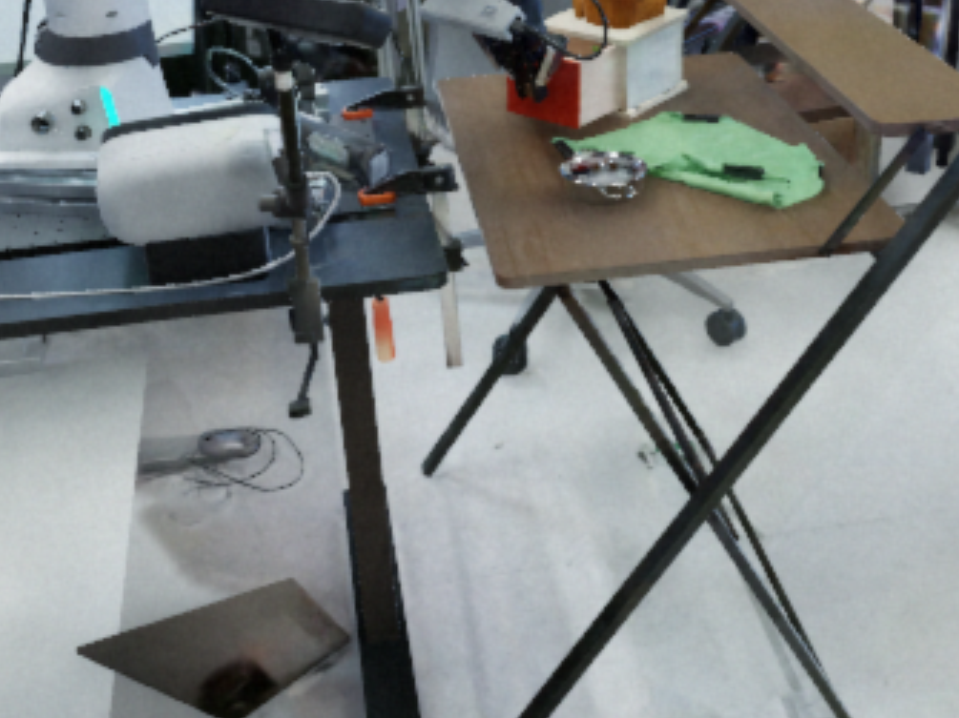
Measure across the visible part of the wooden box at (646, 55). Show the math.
True size ~ 12.1 cm
Edge pixels: (646, 20), (646, 108)
Size in pixels = 108 - 20 = 88 px
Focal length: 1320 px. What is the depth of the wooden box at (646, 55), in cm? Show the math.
Depth = focal length * true size / size in pixels = 1320 * 12.1 / 88 = 181.5 cm
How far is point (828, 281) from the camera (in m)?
2.743
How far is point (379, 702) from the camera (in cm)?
170.4
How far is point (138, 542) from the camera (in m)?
2.125
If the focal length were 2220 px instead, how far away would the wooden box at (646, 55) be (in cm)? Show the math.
Depth = focal length * true size / size in pixels = 2220 * 12.1 / 88 = 305.2 cm
